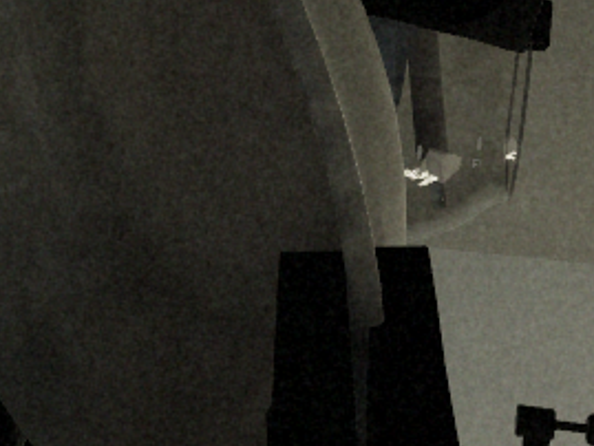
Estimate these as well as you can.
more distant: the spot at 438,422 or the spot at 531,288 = spot at 531,288
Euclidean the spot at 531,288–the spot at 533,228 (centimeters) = 6.8
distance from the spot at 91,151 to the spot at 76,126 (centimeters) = 0.5
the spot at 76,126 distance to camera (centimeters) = 18.8
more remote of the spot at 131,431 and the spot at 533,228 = spot at 533,228
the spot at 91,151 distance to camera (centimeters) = 18.8
